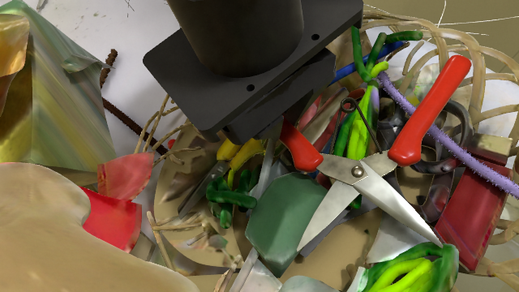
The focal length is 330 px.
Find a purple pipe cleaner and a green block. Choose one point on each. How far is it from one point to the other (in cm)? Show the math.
Purple pipe cleaner: at (487, 172), depth ≈ 21.1 cm
Green block: at (280, 229), depth ≈ 22.1 cm
Gap across the image ≈ 13.6 cm
Depth gap = 22.1 − 21.1 = 1.0 cm
Straight-line distance = √(gap across the image² + depth gap²) = √(13.6² + 1.0²) = 13.6 cm
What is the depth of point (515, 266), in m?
0.191
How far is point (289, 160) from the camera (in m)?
0.259
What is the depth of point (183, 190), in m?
0.264
